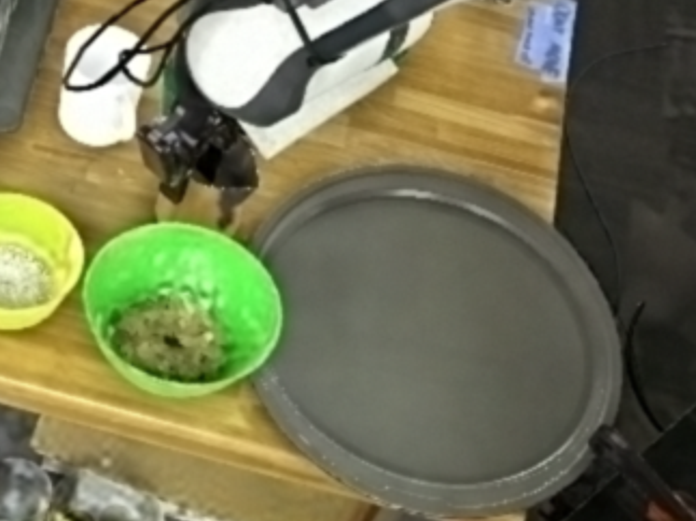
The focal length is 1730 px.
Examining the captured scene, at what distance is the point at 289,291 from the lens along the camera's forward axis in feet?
4.842

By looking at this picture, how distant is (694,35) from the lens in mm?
3001

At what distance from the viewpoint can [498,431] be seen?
1443mm

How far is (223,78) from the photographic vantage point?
3.654ft

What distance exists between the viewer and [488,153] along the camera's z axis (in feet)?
5.369

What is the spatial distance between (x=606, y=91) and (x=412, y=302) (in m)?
1.439

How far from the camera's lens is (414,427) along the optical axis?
4.672 ft

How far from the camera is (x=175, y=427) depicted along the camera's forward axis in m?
1.369

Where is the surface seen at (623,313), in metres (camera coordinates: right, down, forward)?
(0.392, 0.079, 2.591)

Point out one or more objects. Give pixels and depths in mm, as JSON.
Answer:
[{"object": "bright green bowl", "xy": [166, 250], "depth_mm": 1412}, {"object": "dark grey round tray", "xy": [479, 360], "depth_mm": 1483}, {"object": "yellow bowl", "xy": [52, 235], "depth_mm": 1414}]

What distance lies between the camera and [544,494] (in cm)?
140.7

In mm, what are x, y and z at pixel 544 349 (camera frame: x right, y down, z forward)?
(164, 77, 1509)
